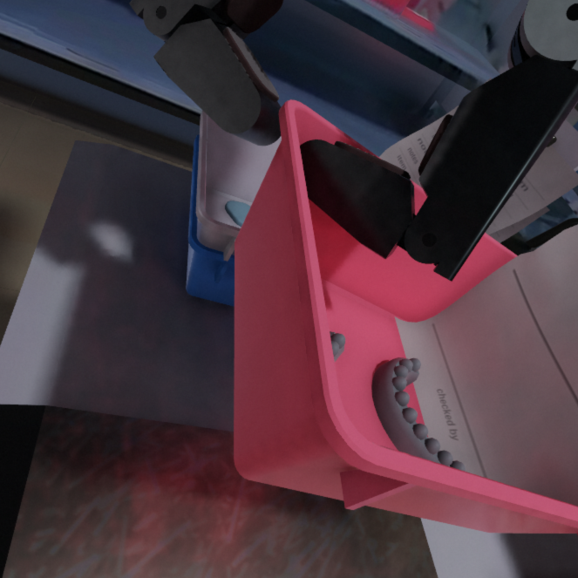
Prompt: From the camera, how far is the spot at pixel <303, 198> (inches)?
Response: 6.0 in

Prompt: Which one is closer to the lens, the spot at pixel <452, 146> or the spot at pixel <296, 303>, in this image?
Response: the spot at pixel <296, 303>

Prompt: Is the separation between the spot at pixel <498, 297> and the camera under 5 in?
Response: no

